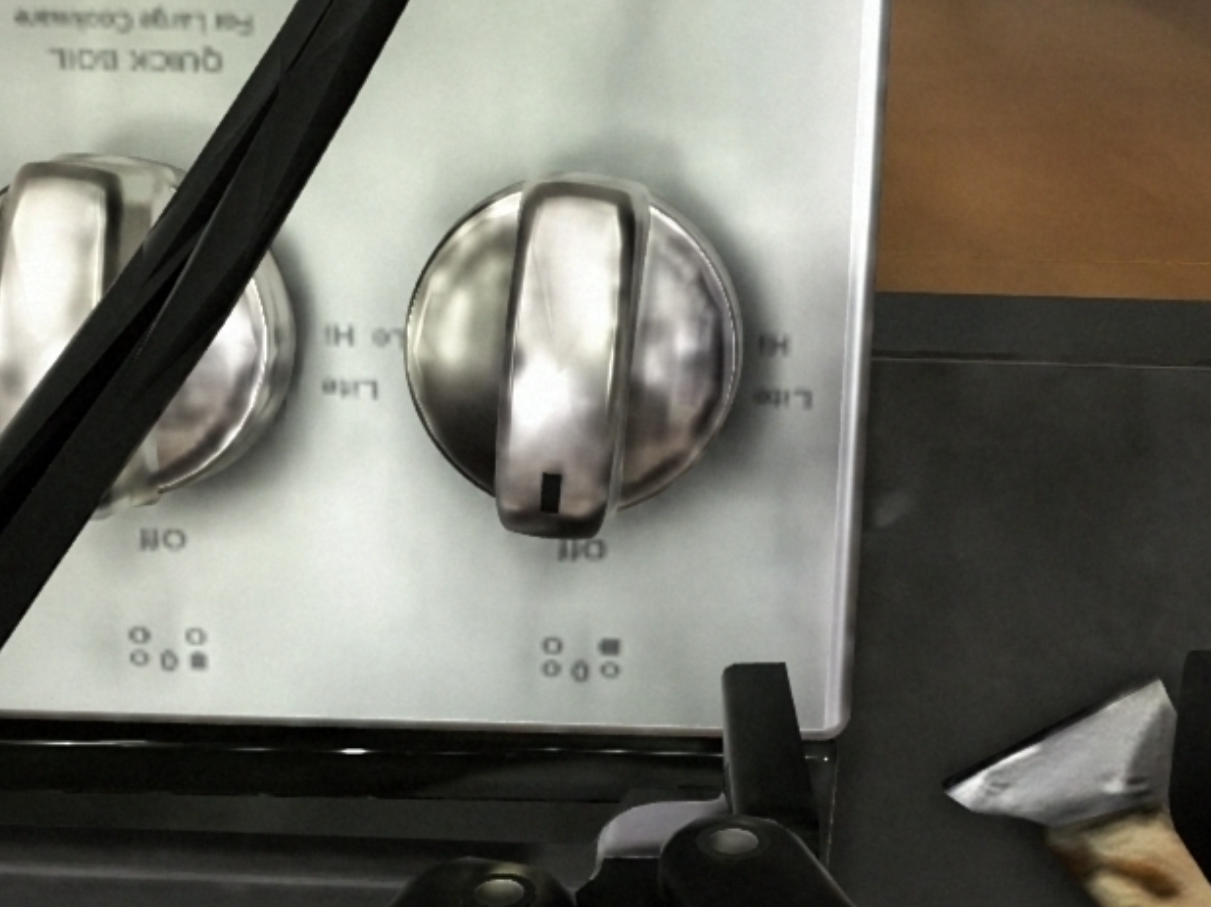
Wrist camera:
Is the breadth of the stove knob at (573, 394) smaller than 3.5 centimetres? (Y/N)
=> N.
